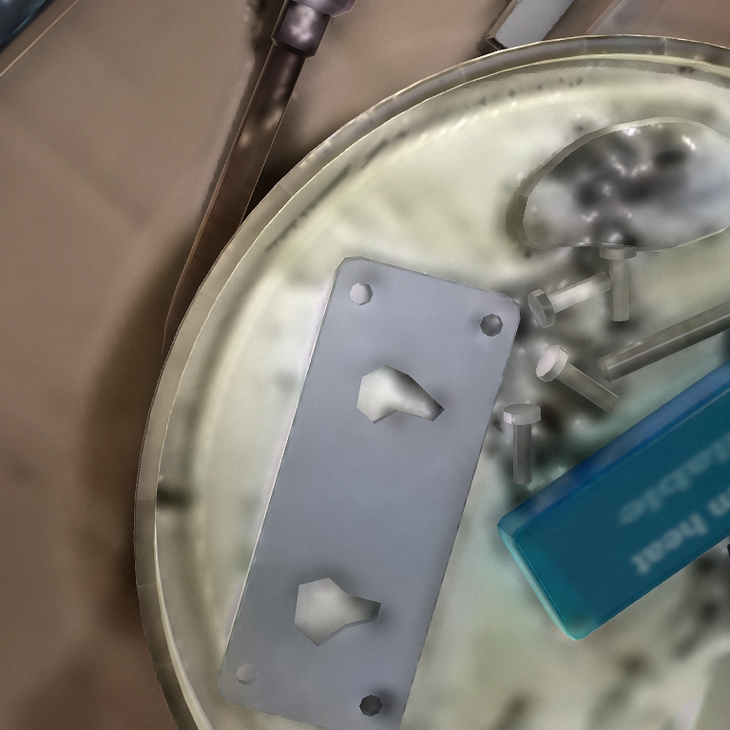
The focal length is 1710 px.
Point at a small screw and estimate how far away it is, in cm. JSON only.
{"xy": [556, 360], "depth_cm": 26.4}
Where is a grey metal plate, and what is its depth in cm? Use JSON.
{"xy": [336, 463], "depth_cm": 26.3}
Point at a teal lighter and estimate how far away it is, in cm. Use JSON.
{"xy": [594, 507], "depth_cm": 26.3}
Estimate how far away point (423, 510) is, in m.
0.27
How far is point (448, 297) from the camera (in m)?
0.26
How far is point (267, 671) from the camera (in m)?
0.27
